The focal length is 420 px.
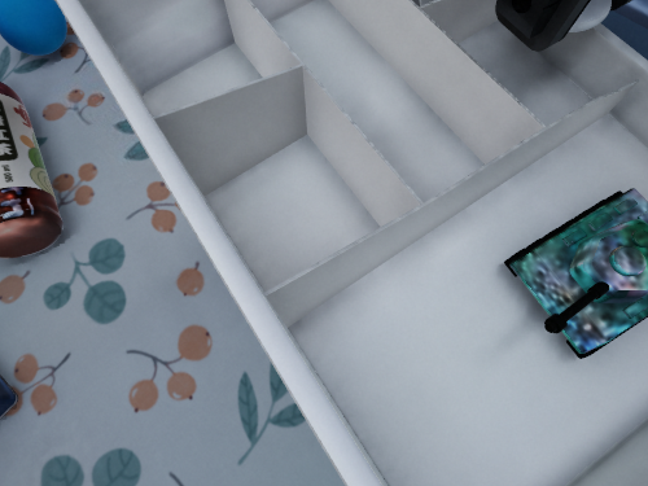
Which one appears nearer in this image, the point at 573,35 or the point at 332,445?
the point at 332,445

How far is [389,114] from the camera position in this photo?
0.168 meters

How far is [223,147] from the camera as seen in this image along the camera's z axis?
140 millimetres

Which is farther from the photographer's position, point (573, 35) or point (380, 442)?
point (573, 35)

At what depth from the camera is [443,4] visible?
0.149 m

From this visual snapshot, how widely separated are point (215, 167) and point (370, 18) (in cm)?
8.8

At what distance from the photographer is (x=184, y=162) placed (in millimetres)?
134

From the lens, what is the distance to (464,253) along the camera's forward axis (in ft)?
0.489

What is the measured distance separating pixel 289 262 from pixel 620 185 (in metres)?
0.121

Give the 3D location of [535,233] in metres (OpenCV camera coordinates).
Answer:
(0.073, -0.003, 0.151)

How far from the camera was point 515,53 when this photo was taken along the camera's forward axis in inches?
6.95

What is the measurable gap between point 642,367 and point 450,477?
68 mm

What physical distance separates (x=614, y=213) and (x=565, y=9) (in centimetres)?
6.2

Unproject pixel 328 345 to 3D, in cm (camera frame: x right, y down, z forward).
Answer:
(0.1, 3.3, 13.9)

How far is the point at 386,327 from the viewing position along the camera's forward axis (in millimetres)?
141

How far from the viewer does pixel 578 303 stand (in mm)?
116

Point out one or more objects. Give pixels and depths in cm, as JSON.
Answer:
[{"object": "white divided tray", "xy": [373, 5], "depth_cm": 16.2}, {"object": "green toy tank", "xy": [578, 283], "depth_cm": 12.8}, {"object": "blue ball", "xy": [30, 8], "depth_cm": 37.9}]

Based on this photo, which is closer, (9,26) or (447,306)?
(447,306)
